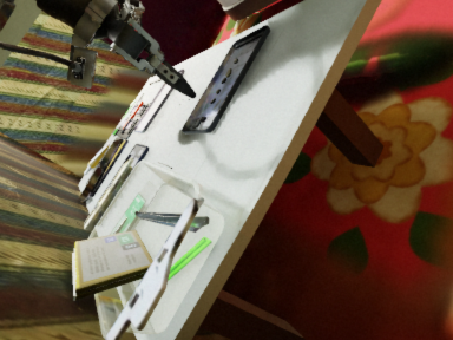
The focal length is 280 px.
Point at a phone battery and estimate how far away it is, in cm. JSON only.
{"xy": [120, 259], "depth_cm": 25.6}
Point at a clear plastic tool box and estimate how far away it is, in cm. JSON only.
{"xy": [176, 193], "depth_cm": 30.0}
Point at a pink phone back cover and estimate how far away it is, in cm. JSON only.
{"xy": [142, 123], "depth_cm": 59.3}
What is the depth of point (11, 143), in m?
0.839
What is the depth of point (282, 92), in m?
0.252
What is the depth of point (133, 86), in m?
0.998
